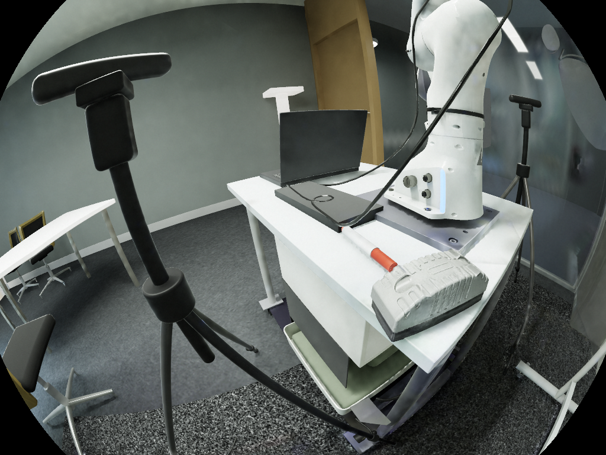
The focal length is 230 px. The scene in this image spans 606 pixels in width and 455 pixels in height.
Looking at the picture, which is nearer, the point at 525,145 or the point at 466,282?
the point at 466,282

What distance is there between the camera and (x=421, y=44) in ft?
0.900

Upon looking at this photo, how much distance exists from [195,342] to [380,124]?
2387mm

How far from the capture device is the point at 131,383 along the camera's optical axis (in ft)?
2.349

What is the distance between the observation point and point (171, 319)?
235 mm

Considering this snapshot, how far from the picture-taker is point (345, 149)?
75.3cm

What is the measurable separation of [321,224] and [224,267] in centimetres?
140.1

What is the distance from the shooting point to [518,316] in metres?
0.772

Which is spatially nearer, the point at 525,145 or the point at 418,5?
the point at 418,5

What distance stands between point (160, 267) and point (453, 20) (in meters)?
0.515

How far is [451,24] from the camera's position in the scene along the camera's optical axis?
178mm

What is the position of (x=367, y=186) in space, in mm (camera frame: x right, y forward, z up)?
(192, 646, 120)

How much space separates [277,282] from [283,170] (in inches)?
36.26

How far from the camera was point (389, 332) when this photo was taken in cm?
19.2

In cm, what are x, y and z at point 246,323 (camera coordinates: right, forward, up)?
(-30.6, 112.3, -52.0)

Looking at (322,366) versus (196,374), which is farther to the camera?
(196,374)

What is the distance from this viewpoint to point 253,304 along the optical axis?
1.262 meters
